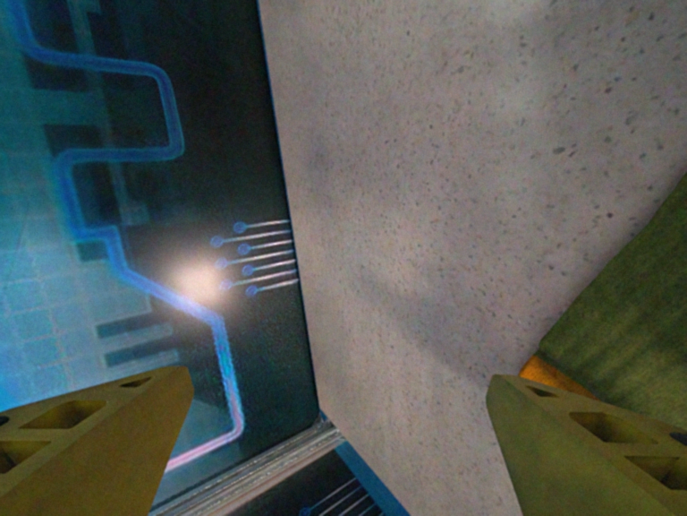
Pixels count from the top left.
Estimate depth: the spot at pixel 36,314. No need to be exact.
14 in
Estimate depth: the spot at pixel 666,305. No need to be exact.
5 in
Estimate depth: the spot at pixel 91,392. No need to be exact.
3 in
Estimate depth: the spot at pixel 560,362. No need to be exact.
6 in
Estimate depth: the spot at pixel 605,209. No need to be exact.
6 in
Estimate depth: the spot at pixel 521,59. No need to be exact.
6 in
